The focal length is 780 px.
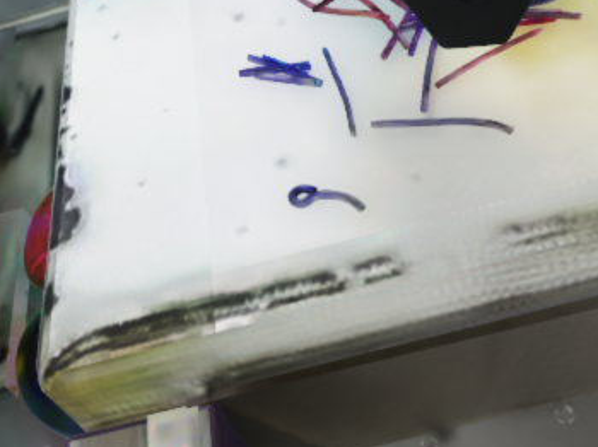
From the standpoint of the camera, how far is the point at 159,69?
254mm

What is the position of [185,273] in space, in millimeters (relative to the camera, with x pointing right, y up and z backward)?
(-29, -13, -202)

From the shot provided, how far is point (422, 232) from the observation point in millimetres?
195

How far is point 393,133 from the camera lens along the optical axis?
0.709ft

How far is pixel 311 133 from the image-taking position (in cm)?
22.3

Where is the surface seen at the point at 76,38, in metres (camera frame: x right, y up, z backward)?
(-0.080, 0.066, -0.274)

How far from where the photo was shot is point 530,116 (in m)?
0.210

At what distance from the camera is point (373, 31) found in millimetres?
243

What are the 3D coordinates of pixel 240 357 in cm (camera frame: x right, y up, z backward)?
(-1.4, -3.2, -19.1)

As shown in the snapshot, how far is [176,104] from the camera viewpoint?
24.2 centimetres

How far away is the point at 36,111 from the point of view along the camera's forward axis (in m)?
1.625

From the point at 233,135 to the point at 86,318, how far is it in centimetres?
6.7

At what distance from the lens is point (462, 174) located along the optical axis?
203 mm
